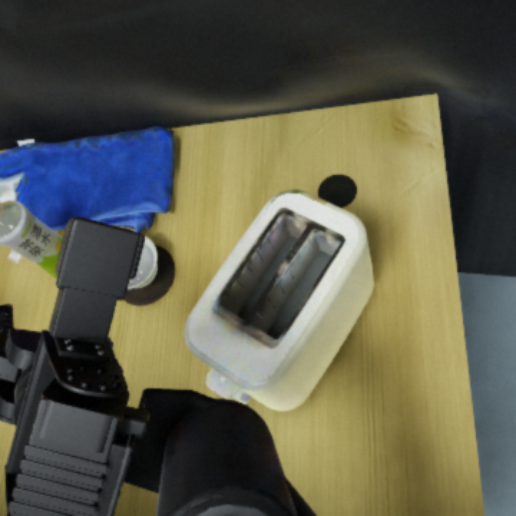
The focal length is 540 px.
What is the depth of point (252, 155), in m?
0.863
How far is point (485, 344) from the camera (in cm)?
135.3
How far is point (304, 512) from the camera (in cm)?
29.1
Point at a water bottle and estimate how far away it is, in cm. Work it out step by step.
Position in the image: (33, 245)
Edge pixels: (11, 249), (32, 213)
Size in the image = sqrt((32 - 11)^2 + (249 - 213)^2) = 42 px
Physical size: about 5.6 cm
Depth = focal length * physical size / size in the image = 540 * 5.6 / 42 = 72.0 cm
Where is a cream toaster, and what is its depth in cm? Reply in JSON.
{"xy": [294, 328], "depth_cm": 56.3}
